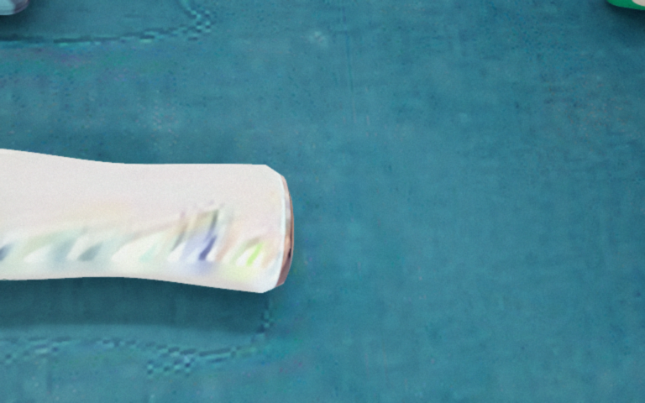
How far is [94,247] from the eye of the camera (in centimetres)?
83.9

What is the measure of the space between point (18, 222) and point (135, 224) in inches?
2.26

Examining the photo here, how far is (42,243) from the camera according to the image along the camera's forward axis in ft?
2.73

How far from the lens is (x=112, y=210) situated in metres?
0.84

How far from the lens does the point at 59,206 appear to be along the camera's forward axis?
2.725 ft

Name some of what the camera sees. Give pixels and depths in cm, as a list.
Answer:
- white bottle (236, 245): 85.1 cm

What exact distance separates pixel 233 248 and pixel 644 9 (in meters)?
0.34

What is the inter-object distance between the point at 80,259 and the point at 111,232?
0.02 metres

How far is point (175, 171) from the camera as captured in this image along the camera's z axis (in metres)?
0.86

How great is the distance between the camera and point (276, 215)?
2.801 feet

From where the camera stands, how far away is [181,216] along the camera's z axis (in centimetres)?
84.5

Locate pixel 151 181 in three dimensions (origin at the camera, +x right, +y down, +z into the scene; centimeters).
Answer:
(-8.6, -1.0, 84.9)

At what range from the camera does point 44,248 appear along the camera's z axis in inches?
32.78

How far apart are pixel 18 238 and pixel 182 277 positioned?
0.289 feet

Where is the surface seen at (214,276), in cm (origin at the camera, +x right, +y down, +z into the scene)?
(-5.5, 3.8, 86.2)
